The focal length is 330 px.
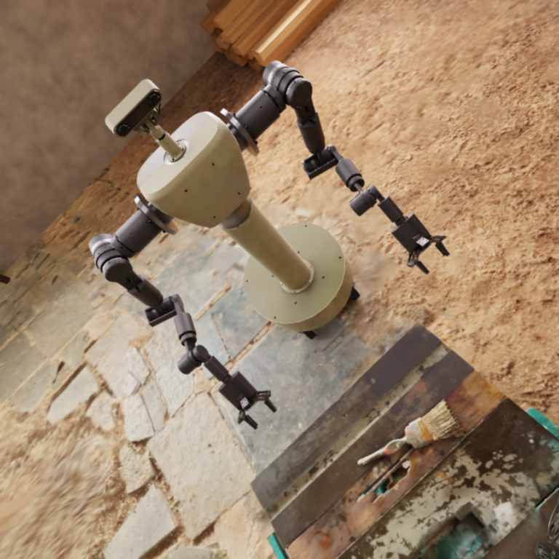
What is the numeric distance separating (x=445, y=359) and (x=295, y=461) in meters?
0.430

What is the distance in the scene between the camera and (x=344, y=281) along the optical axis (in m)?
1.608

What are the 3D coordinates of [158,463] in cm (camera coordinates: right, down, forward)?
(-75.4, 114.3, 204.2)

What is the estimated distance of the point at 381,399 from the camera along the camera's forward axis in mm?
770

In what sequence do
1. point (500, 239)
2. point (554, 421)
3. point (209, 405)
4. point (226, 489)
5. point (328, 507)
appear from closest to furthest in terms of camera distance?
point (328, 507)
point (554, 421)
point (500, 239)
point (226, 489)
point (209, 405)

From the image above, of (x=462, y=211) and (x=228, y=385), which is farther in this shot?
(x=462, y=211)

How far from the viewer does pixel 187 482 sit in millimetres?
1900

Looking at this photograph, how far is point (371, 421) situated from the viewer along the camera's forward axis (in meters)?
0.765

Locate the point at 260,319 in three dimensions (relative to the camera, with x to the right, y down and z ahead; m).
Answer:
(-0.124, 0.255, 2.110)

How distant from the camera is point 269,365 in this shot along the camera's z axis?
195.0 centimetres

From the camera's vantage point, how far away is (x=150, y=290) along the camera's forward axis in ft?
3.774

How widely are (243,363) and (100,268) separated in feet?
3.967

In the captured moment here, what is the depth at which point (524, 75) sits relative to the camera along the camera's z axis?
1.980m

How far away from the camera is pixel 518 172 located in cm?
176.5

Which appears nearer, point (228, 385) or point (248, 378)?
point (228, 385)

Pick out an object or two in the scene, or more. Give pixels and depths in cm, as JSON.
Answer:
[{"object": "paint brush", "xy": [426, 429], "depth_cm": 69.7}]

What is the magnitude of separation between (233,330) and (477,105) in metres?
2.095

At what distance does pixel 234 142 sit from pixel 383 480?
0.936m
